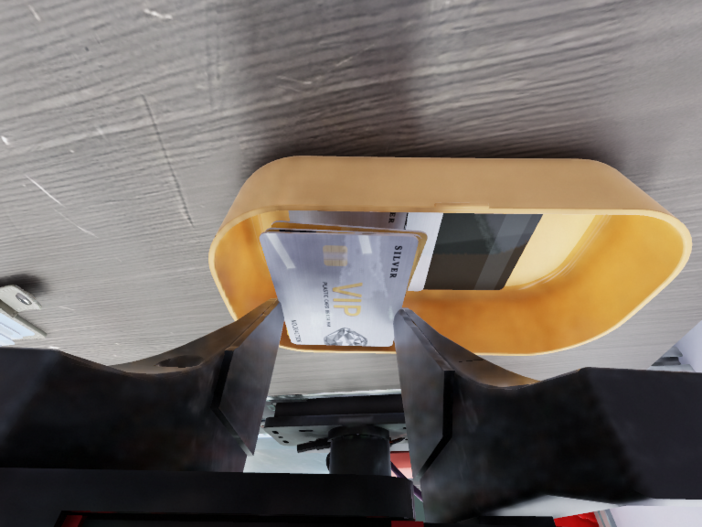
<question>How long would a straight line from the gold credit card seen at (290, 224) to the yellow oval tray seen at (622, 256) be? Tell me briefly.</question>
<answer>Best guess: 155 millimeters.</answer>
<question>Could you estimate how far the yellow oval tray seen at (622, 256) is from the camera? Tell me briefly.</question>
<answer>It's roughly 151 millimeters from the lens.</answer>
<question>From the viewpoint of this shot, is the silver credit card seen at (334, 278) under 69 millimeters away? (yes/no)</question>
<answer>No</answer>
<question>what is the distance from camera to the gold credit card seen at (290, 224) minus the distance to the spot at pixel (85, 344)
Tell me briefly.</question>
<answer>Estimated -162 millimeters.</answer>
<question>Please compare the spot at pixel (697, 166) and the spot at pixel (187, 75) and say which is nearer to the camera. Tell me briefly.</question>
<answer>The spot at pixel (187, 75), it seems.</answer>
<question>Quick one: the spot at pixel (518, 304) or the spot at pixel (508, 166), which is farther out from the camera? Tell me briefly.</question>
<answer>That's the spot at pixel (518, 304).</answer>
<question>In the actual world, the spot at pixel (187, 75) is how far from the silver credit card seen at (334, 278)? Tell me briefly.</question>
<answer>I get 93 millimeters.</answer>
